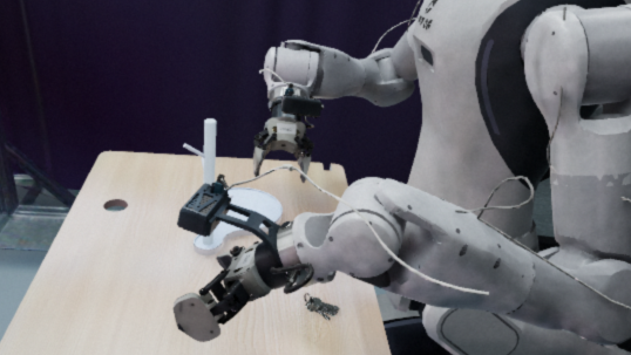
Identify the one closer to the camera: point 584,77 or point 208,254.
Point 584,77
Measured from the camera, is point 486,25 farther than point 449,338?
No
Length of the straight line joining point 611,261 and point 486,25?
340 millimetres
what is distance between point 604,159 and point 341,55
646 millimetres
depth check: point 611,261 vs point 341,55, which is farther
Point 341,55
